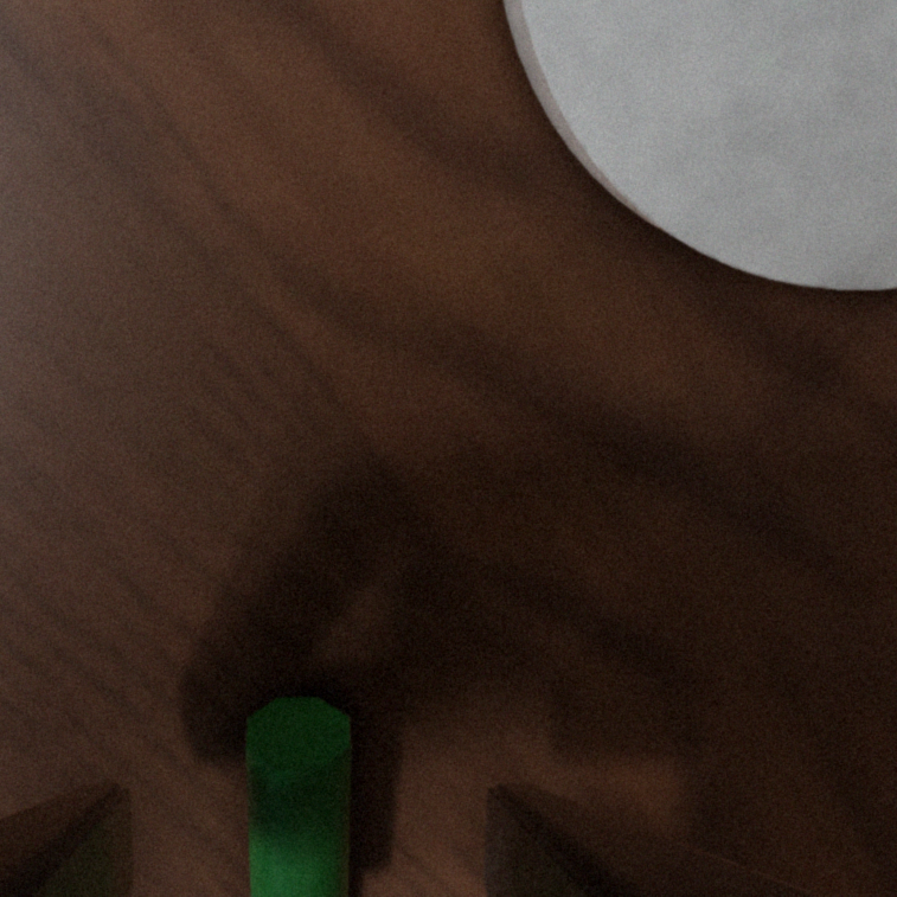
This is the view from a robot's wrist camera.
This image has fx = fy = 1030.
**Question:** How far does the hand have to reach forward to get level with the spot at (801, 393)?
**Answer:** 0.006m

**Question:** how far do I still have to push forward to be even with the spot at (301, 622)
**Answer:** 0.011m

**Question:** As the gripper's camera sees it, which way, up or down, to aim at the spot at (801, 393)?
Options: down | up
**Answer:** up

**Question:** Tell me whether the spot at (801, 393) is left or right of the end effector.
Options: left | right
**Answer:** right

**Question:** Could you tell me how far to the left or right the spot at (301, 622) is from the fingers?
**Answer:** 0.001m left

